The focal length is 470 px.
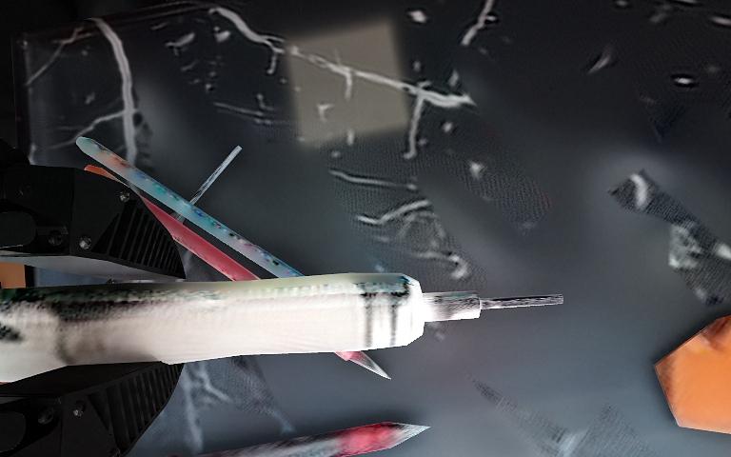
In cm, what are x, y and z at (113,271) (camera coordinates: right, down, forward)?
(-8.0, 1.4, 15.0)

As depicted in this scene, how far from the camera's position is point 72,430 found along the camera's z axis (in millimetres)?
112

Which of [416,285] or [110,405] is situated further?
[416,285]

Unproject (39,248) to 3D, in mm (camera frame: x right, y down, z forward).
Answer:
(-79, 5, 115)

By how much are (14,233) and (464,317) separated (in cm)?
12.7

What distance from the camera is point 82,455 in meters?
0.12

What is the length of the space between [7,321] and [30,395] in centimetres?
4.7

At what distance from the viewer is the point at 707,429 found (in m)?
0.19

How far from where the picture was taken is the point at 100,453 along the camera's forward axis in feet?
0.40

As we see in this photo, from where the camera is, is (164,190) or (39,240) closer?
(39,240)

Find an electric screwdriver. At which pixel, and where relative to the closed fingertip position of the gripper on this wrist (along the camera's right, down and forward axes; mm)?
(87, 335), offset (-7, 1, -29)

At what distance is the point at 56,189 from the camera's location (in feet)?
0.37

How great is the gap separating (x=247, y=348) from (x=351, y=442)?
67 millimetres

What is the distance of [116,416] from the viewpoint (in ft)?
0.43

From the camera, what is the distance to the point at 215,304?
0.15m

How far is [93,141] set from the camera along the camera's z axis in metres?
0.21

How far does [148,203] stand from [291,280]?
0.09 m

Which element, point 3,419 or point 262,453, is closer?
point 3,419
